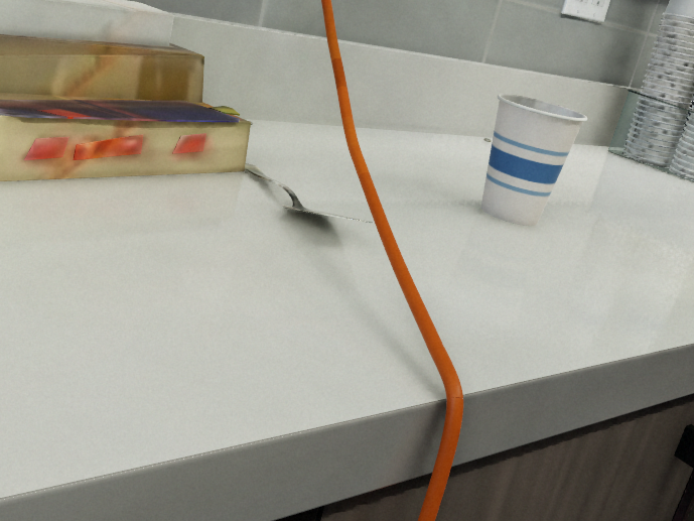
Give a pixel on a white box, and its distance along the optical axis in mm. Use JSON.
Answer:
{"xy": [81, 12], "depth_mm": 689}

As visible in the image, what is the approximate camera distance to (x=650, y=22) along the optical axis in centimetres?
144.4

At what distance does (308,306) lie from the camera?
512 mm

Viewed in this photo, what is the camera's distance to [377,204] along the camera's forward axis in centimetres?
56.5

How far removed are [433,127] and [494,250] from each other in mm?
509

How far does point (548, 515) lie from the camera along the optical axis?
0.597 meters

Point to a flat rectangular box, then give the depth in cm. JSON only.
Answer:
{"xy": [7, 135], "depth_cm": 58.2}

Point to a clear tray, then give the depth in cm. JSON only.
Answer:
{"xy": [669, 130], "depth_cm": 133.3}

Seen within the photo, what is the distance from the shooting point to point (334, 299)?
53.2 centimetres

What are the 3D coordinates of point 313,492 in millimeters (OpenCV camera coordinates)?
(-16, 113, 402)

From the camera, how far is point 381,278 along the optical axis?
587 mm

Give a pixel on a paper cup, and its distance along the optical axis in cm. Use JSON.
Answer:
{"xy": [524, 156], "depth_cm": 78.5}

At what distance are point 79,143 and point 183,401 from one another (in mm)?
318

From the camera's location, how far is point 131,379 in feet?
1.273

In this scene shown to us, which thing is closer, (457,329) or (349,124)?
(457,329)

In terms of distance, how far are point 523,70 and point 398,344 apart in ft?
2.949

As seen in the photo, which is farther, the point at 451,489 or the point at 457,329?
the point at 457,329

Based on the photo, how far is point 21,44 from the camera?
2.126 feet

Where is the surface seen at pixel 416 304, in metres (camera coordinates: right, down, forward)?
(0.041, 0.026, 0.485)

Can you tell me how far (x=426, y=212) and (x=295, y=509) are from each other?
0.429m

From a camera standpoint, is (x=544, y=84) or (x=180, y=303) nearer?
(x=180, y=303)
